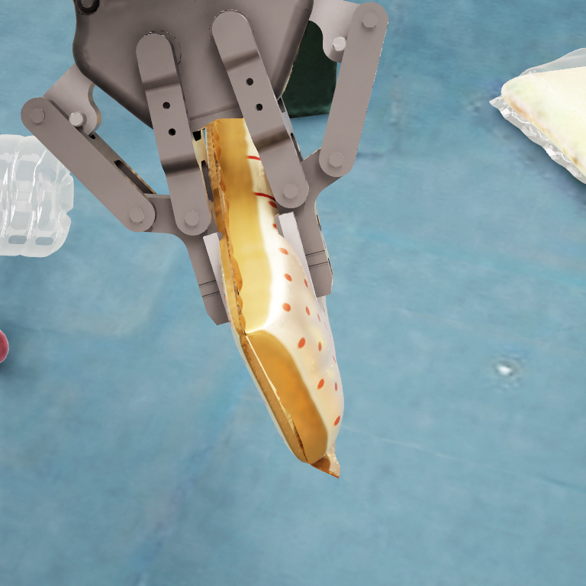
pixel (314, 577) camera distance: 71.4 centimetres
measured depth of pixel (426, 294): 84.3 centimetres
measured depth of pixel (170, 226): 55.0 centimetres
depth of pixel (571, 398): 78.8 centimetres
pixel (426, 546) camera distance: 72.5 centimetres
pixel (416, 88) depth from viewpoint: 97.3 centimetres
pixel (432, 544) distance from lens: 72.6 centimetres
